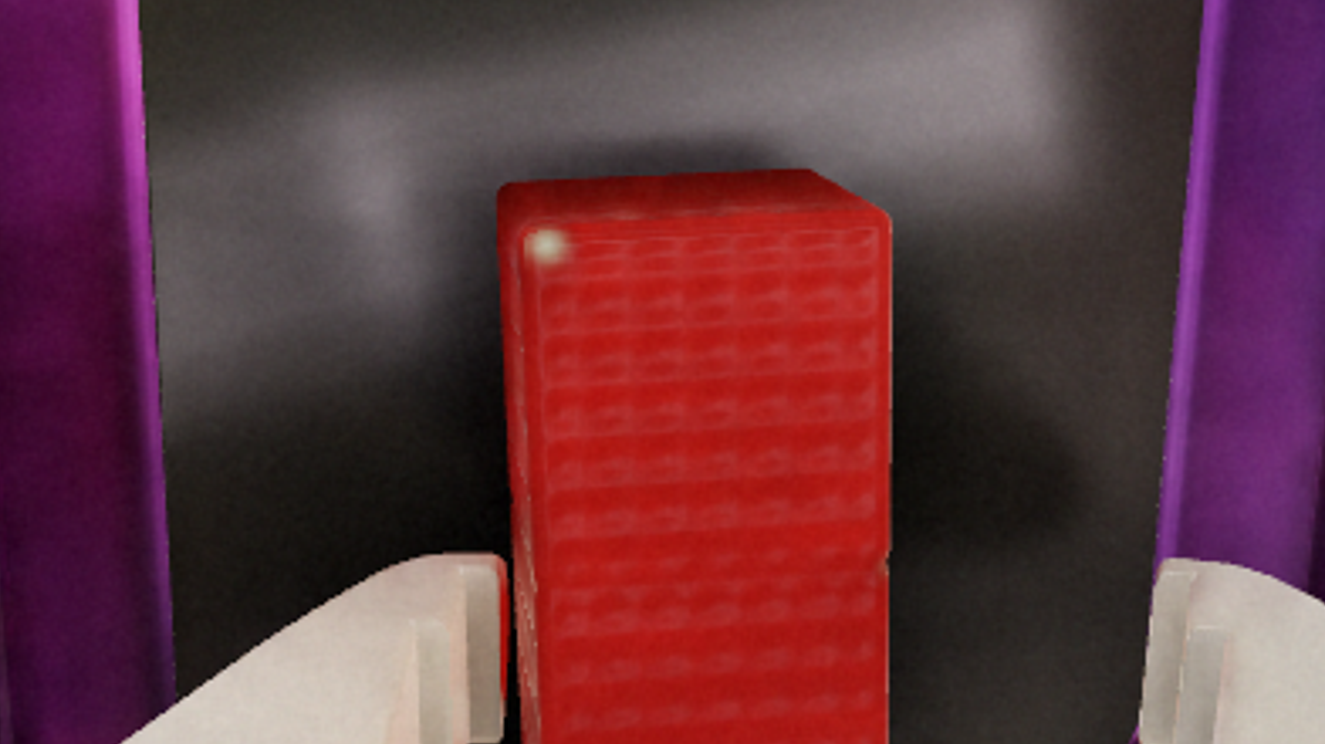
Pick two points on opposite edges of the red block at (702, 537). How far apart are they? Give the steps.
Actual span ≈ 2.2 cm
Endpoints: (514, 547), (888, 529)
Span in pixels = √((888 − 514)² + (547 − 529)²) = 374 px
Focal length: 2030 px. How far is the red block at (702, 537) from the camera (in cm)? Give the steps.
Distance = focal length × actual span / span in pixels = 2030 × 2.2 / 374 = 11.9 cm
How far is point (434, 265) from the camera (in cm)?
12.7
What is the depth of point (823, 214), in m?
0.11
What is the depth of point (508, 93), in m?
0.12
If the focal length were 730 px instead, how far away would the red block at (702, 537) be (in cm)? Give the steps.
Distance = focal length × actual span / span in pixels = 730 × 2.2 / 374 = 4.3 cm
